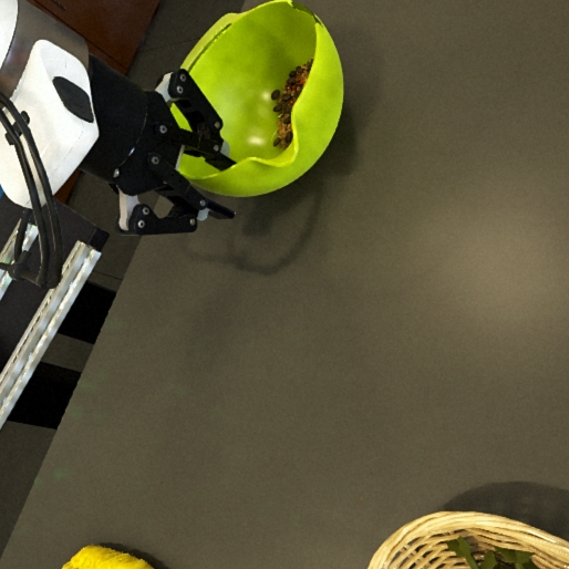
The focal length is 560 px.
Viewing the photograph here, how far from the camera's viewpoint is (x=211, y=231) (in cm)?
59.1

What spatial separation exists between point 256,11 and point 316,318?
295 mm

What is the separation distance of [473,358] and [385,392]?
0.067m

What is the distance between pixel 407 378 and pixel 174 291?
29.2 cm

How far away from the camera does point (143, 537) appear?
1.637 feet

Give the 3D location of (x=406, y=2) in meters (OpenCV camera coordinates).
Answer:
(0.118, -0.271, 0.527)

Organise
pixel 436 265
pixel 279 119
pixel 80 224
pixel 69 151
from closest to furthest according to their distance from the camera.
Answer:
1. pixel 69 151
2. pixel 436 265
3. pixel 279 119
4. pixel 80 224

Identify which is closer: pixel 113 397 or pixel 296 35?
pixel 296 35

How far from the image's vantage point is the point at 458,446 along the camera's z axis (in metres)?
0.357

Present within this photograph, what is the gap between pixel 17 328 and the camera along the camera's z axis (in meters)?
0.781

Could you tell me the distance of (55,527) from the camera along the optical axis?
0.581 m

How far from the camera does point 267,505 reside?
43.0 cm

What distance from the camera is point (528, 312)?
0.358 metres

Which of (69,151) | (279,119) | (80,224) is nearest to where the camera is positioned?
(69,151)

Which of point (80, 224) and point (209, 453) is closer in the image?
point (209, 453)

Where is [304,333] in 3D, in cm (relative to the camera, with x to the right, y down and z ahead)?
(1.7, 4.0, 46.5)

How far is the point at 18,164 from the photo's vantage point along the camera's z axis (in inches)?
12.15

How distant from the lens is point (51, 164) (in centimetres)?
30.2

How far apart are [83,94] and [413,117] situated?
27.6 centimetres

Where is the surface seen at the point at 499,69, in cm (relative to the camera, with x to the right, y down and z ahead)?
(16.9, -16.9, 43.5)

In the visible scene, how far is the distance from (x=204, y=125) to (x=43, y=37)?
163 millimetres

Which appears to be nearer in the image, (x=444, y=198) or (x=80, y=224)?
(x=444, y=198)

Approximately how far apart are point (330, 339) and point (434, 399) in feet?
0.328
